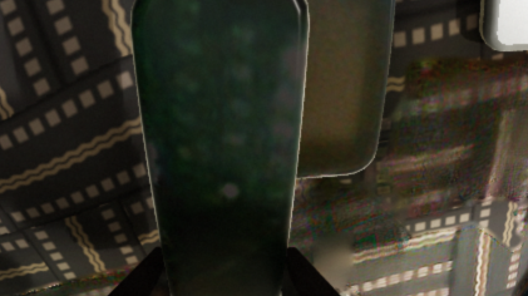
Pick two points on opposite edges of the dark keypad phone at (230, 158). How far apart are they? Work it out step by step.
Real span ≈ 3.2 cm
Endpoints: (145, 158), (298, 158)
Span in pixels = 298 - 145 = 153 px
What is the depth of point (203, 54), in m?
0.070
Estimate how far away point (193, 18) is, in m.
0.066
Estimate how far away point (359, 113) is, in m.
0.135
